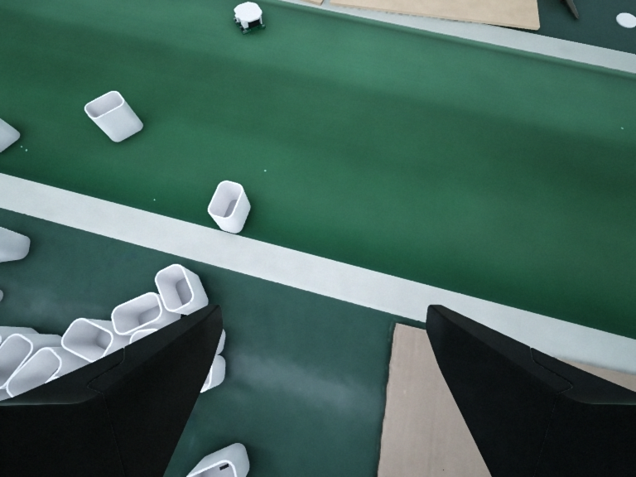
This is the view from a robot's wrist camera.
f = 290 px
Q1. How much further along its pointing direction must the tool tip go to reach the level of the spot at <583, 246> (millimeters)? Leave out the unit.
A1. 230

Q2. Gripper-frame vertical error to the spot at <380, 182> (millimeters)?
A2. up by 21

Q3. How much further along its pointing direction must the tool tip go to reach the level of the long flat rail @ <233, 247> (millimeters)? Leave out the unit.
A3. 218

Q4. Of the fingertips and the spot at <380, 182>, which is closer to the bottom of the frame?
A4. The fingertips.

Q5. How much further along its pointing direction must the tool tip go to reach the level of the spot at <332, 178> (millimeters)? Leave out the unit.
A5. 275

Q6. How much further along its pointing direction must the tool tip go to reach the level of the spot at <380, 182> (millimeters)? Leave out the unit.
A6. 273

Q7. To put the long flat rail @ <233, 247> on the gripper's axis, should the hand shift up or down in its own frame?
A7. down

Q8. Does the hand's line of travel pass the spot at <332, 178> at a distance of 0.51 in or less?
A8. Nope.

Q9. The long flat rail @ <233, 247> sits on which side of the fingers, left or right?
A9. left

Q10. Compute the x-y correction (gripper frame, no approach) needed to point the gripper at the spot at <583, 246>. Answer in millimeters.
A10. right by 307, then down by 48

